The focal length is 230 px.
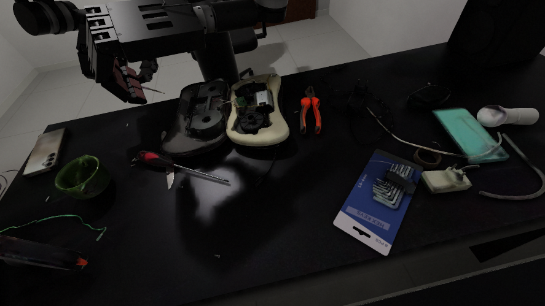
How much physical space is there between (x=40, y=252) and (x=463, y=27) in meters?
1.211

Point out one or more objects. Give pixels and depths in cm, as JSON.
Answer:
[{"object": "phone", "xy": [43, 157], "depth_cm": 64.7}, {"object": "dark cover", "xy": [199, 135], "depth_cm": 61.0}, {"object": "teal slab", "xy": [450, 119], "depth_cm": 58.6}, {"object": "blue package", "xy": [378, 203], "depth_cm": 47.8}]

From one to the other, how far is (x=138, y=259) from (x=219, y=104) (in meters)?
0.419

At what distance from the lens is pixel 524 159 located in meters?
0.508

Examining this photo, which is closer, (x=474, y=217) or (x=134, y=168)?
(x=474, y=217)

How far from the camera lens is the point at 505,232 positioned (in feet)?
2.274

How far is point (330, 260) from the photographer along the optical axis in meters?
0.424

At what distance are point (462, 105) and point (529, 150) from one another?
0.172 m

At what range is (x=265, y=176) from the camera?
1.782 feet

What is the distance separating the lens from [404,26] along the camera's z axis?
1.752 m

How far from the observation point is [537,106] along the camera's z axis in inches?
23.70

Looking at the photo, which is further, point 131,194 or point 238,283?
point 131,194

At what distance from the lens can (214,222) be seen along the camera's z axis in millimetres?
489

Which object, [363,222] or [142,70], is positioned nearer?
[363,222]

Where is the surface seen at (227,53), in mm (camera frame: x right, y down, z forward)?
(-192, -423, 963)

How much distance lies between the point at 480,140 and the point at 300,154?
0.408 m

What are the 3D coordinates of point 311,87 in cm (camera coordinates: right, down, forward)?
(12.0, -20.5, 71.9)

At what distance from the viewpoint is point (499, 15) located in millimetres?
637
